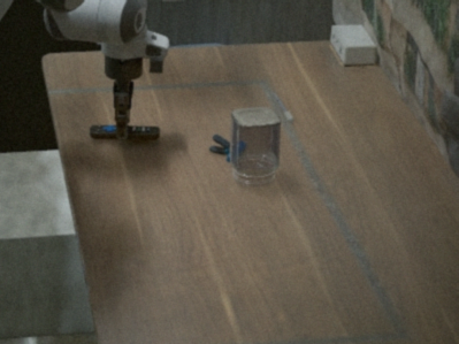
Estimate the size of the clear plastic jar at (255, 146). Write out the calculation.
Actual size ≈ 14.9 cm
Opposite edges: (255, 107), (255, 186)
Size in pixels = 186 - 107 = 79 px
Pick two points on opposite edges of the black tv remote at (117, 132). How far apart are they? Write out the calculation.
Actual size ≈ 13.9 cm
Opposite edges: (89, 131), (159, 134)
Size in pixels = √((159 - 89)² + (134 - 131)²) = 70 px
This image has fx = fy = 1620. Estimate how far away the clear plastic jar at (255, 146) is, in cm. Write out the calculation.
Distance from the camera = focal length × actual size / size in pixels = 1620 × 14.9 / 79 = 305.5 cm
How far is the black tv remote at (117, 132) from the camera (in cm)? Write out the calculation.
Distance from the camera = focal length × actual size / size in pixels = 1620 × 13.9 / 70 = 321.7 cm
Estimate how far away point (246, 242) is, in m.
2.87
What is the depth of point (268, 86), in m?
3.48
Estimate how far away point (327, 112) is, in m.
3.37
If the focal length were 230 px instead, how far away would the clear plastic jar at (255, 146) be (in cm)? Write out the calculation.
Distance from the camera = focal length × actual size / size in pixels = 230 × 14.9 / 79 = 43.4 cm
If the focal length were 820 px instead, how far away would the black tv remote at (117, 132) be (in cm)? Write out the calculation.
Distance from the camera = focal length × actual size / size in pixels = 820 × 13.9 / 70 = 162.8 cm
